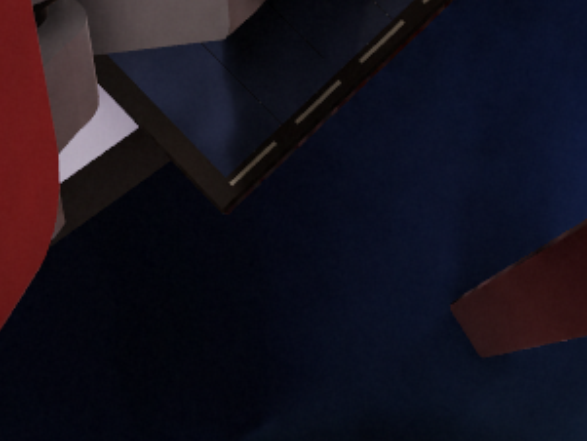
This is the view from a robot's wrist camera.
Operator: Camera-to-surface at (67, 51) range? Answer in a sentence.
Robot: The z-distance from the camera to the surface at (67, 51) is 9.9 cm.
Operator: Depth reading at the surface at (236, 174)? Answer in a sentence.
Robot: From where the picture was taken, the surface at (236, 174) is about 14.3 cm away.
Operator: How far off is the surface at (314, 65) from whoever took this picture? Answer in a sentence.
Robot: In this image, the depth of the surface at (314, 65) is roughly 14.4 cm.
Operator: Does the surface at (34, 75) or the surface at (116, 125) sit farther from the camera? Answer in a sentence.
Robot: Comparing the surface at (34, 75) with the surface at (116, 125), the object at greater depth is the surface at (116, 125).
Operator: In the actual world, the surface at (209, 63) is how far from the surface at (34, 75)? Answer in a sentence.
Robot: The 3D distance between the surface at (209, 63) and the surface at (34, 75) comes to 6.9 cm.
Operator: Give the depth of the surface at (326, 86) relative to the camera. Answer in a sentence.
Robot: The distance between the lens and the surface at (326, 86) is 14.3 cm.
Operator: Estimate the distance from the camera to the surface at (209, 63). Answer in a sentence.
Robot: The camera sees the surface at (209, 63) at a depth of 14.5 cm.
